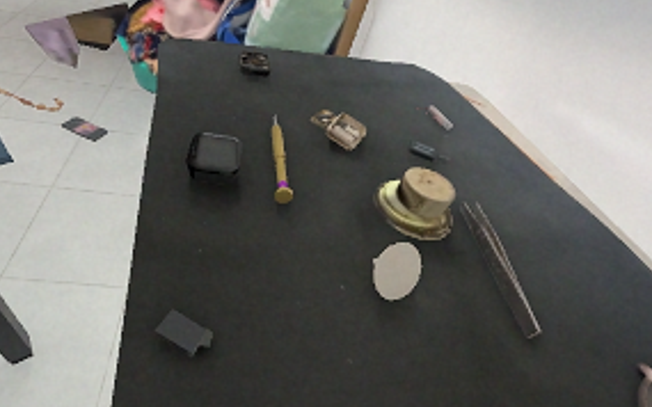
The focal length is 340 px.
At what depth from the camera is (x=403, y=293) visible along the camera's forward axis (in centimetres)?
24.8

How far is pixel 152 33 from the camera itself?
3.833 ft

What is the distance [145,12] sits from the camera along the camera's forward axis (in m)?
1.147

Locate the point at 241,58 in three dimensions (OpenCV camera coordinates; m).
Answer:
(-0.113, -0.178, 0.406)

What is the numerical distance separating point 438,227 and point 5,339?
2.338 feet

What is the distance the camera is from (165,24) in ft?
3.903

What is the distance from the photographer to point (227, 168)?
247 mm

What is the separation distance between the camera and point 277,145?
1.006 ft

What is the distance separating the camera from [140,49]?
117.2 centimetres

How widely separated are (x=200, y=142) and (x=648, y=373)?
0.327 meters

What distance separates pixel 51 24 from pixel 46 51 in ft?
1.039

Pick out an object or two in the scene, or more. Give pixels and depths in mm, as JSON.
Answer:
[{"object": "round beige cylinder", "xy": [426, 204], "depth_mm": 288}, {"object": "lilac cloth", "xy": [53, 46], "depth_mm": 1294}, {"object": "white suction cup", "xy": [399, 270], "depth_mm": 242}, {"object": "blue shopping bag", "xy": [229, 30], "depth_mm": 1147}]

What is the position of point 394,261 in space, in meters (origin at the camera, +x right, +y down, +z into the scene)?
(0.035, 0.037, 0.238)

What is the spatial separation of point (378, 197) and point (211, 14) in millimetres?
1206

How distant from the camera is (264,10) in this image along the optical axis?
1081 millimetres
